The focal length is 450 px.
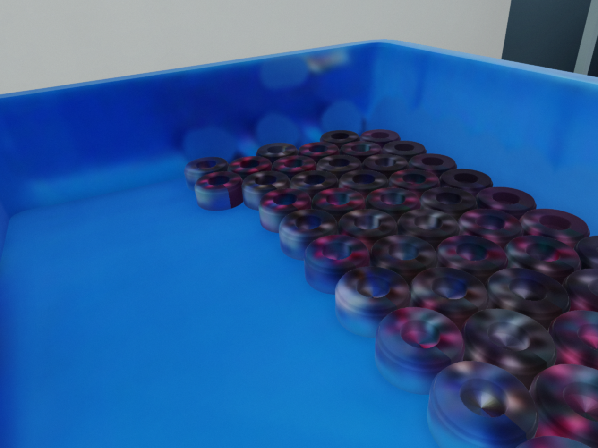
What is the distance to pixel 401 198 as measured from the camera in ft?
0.950

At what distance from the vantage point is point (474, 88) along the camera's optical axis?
1.016 ft

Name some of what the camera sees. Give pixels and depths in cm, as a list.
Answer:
- stator (454, 409): 15.0 cm

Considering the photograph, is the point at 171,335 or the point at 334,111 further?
the point at 334,111

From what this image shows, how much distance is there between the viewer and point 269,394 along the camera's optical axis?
179 millimetres

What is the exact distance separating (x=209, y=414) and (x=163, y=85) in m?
0.253

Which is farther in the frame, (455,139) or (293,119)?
(293,119)

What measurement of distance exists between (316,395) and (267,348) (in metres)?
0.034

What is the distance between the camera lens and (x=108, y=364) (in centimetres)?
19.7

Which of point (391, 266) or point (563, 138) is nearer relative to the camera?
point (391, 266)

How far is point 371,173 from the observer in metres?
0.319

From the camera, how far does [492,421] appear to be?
0.479 feet

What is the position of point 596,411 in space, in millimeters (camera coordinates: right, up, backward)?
(102, -65, -154)

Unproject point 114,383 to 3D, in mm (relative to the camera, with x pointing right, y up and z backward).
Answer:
(-77, -67, -187)

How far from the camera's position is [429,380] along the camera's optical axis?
0.170 m

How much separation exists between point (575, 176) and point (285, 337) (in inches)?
7.46

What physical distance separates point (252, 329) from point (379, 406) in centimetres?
6.9

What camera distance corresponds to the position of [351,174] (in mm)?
320
